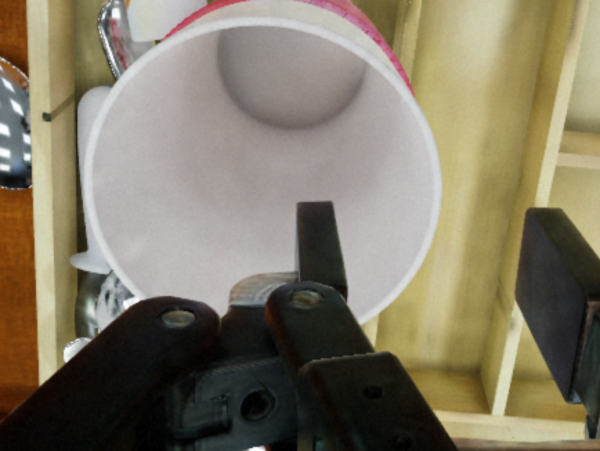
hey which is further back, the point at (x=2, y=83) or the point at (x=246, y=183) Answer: the point at (x=2, y=83)
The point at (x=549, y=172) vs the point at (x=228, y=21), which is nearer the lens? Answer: the point at (x=228, y=21)
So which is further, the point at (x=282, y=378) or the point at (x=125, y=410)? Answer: the point at (x=282, y=378)
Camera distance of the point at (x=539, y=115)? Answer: 0.36 m
